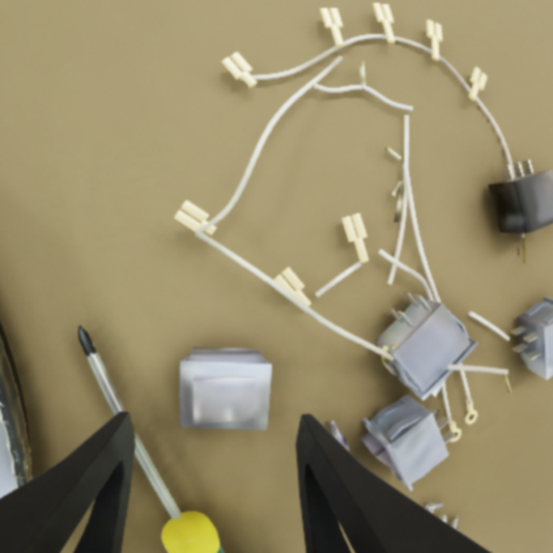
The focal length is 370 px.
the grey block seen at (x=241, y=394) along-axis distance ahead of gripper ... 14 mm
the white wires seen at (x=184, y=218) along-axis distance ahead of gripper ... 40 mm
the black switch along-axis distance ahead of gripper ... 36 mm
the spot at pixel (x=438, y=361) along-axis distance ahead of gripper ... 17 mm
the spot at pixel (x=492, y=404) along-axis distance ahead of gripper ... 29 mm
the white wires seen at (x=184, y=218) L-R distance from jaws ... 10 mm left
Up/down (gripper camera) from the tool axis to the black switch ... Up
